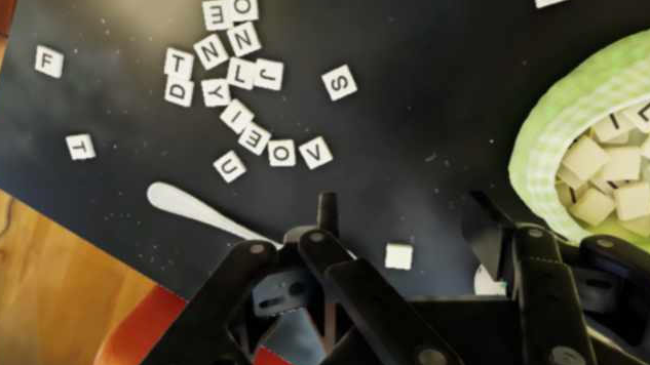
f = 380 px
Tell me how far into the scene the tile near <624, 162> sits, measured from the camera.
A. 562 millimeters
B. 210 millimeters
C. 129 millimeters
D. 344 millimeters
B
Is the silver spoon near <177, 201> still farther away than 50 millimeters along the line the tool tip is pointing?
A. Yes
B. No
A
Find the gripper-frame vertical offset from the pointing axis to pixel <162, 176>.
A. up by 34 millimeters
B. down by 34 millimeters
B
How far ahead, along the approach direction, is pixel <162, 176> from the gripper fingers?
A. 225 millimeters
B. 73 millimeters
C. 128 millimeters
C
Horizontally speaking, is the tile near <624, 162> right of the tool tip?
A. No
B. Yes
B
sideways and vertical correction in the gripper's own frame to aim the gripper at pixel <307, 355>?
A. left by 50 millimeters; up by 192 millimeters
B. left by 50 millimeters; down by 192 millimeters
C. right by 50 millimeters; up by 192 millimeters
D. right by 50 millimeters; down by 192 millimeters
B
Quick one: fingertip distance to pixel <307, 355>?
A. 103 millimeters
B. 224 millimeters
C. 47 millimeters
B
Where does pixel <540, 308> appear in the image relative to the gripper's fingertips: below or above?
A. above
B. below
B
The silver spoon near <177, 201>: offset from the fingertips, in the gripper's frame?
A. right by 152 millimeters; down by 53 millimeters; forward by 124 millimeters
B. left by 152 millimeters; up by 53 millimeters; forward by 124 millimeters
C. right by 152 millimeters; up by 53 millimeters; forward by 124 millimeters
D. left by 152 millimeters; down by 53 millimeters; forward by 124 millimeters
D
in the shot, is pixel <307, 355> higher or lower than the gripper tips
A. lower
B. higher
A
